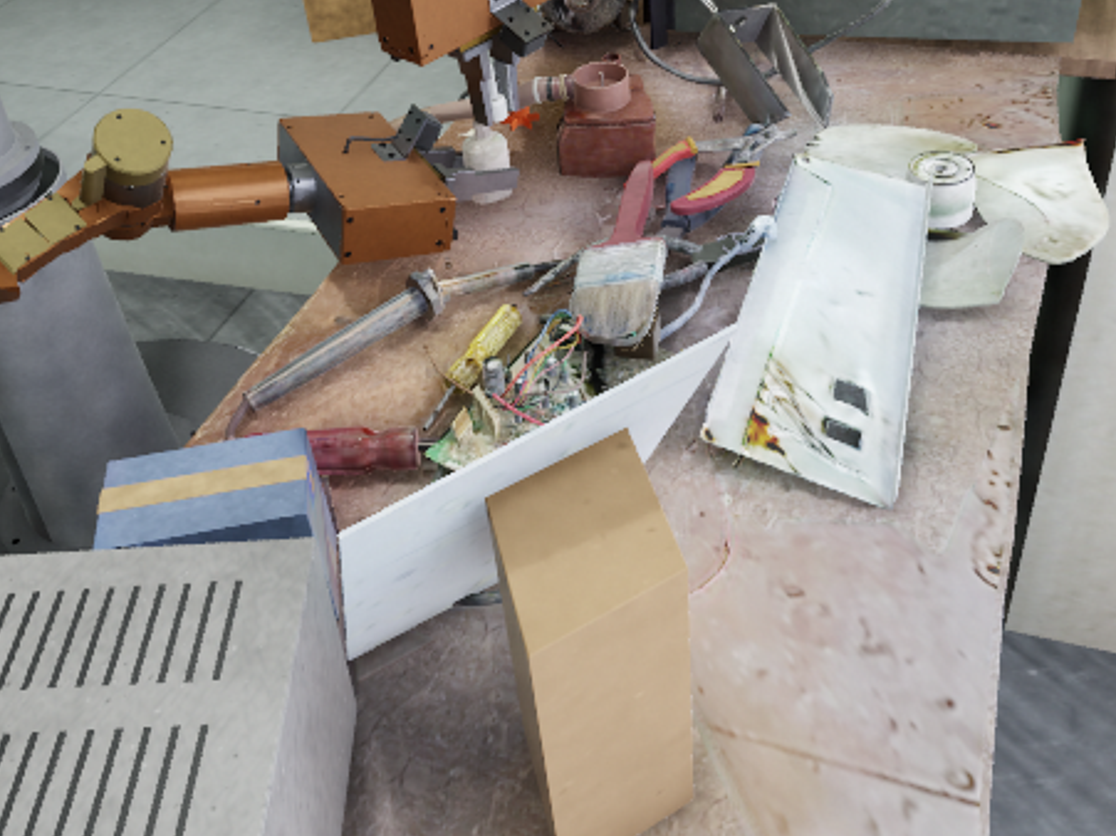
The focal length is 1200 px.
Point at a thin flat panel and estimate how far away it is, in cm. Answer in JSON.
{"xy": [409, 570], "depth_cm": 51.6}
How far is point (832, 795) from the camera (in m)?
0.531
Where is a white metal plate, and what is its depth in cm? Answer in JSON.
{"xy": [812, 320], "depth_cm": 74.5}
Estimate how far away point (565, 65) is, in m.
1.113
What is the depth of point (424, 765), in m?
0.564
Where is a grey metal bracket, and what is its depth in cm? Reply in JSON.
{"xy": [723, 45], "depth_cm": 97.3}
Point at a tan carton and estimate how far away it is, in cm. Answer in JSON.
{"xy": [605, 770], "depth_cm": 48.2}
